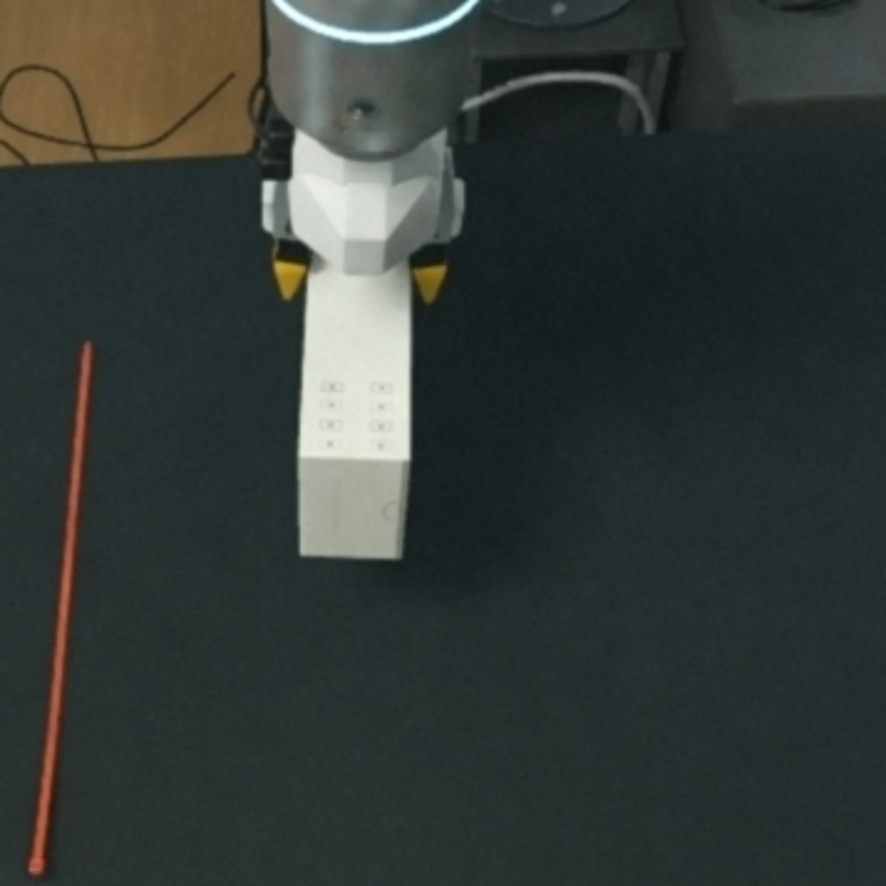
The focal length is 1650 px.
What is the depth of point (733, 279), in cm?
120.9
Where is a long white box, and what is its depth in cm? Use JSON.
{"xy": [348, 505], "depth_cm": 94.6}
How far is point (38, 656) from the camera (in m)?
1.077
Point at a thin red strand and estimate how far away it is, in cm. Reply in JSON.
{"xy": [70, 542], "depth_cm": 112.5}
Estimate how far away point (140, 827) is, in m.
1.001
